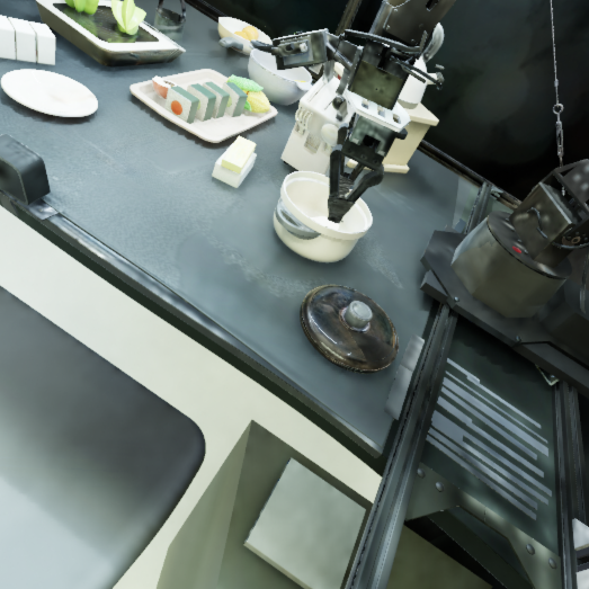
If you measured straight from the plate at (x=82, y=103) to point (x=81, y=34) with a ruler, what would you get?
A straight line from the plate at (x=82, y=103) to point (x=81, y=34) would be 145 mm long.
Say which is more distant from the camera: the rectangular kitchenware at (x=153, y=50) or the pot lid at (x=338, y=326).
From the camera's viewpoint, the farther of the rectangular kitchenware at (x=153, y=50) and the pot lid at (x=338, y=326) is the rectangular kitchenware.
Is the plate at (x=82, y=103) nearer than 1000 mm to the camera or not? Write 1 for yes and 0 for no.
1
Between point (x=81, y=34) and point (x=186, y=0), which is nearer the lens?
Of point (x=186, y=0) and point (x=81, y=34), the lower depth value goes to point (x=81, y=34).
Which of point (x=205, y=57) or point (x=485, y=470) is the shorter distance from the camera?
Out of point (x=205, y=57) and point (x=485, y=470), closest to the camera is point (x=485, y=470).
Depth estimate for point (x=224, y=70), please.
The range from the camera to point (x=224, y=70) is 815 mm.
